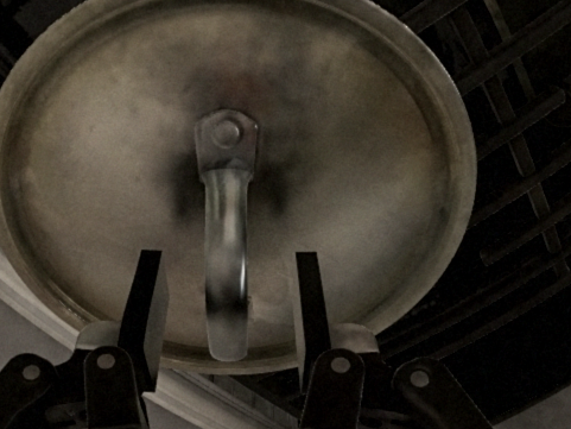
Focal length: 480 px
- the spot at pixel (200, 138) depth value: 147 mm
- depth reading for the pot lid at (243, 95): 144 mm
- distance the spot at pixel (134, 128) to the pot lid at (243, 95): 37 mm
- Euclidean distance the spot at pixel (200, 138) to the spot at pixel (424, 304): 377 mm
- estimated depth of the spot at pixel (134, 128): 147 mm
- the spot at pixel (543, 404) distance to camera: 351 mm
